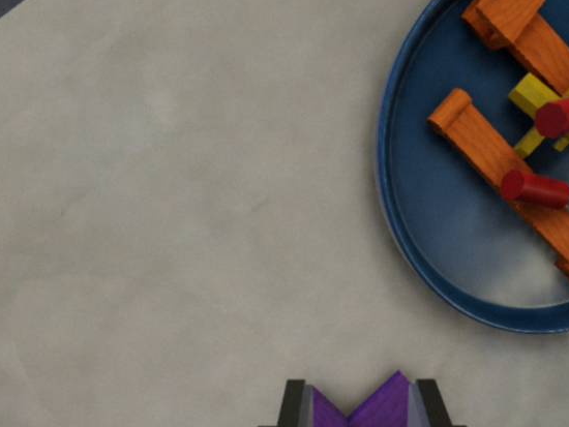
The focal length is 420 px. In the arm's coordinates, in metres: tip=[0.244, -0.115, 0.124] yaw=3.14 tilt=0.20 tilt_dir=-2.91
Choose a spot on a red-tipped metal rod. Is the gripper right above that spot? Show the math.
Red-tipped metal rod: pixel (556, 200)
Going straight down, the gripper lands at: (302, 276)
Gap right in the picture ≈ 0.150 m
Gap up in the picture ≈ 0.051 m
Picture right, in the arm's axes = (cos(yaw), sin(yaw)) = (cos(3.14), sin(3.14)) = (-1.000, 0.002)
Picture up, in the arm's axes = (-sin(yaw), cos(yaw)) = (-0.002, -1.000)
Move = gap right × picture right + gap up × picture up = 0.150 × (-1.000, 0.002) + 0.051 × (-0.002, -1.000) = (-0.150, -0.051) m
Goal = tip + move = (0.244, -0.115) + (-0.150, -0.051) = (0.094, -0.166) m
Distance to move = √((-0.150)² + (-0.051)²) = 0.158 m
Lined up (within 0.02 m)? 0.158 ≥ 0.02, so no
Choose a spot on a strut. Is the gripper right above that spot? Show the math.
Strut: pixel (492, 8)
Going straight down, the gripper lands at: (302, 276)
Gap right in the picture ≈ 0.107 m
Gap up in the picture ≈ 0.160 m
Picture right, in the arm's axes = (cos(yaw), sin(yaw)) = (cos(3.14), sin(3.14)) = (-1.000, 0.002)
Picture up, in the arm's axes = (-sin(yaw), cos(yaw)) = (-0.002, -1.000)
Move = gap right × picture right + gap up × picture up = 0.107 × (-1.000, 0.002) + 0.160 × (-0.002, -1.000) = (-0.107, -0.160) m
Goal = tip + move = (0.244, -0.115) + (-0.107, -0.160) = (0.137, -0.275) m
Distance to move = √((-0.107)² + (-0.160)²) = 0.192 m
Lined up (within 0.02 m)? 0.192 ≥ 0.02, so no
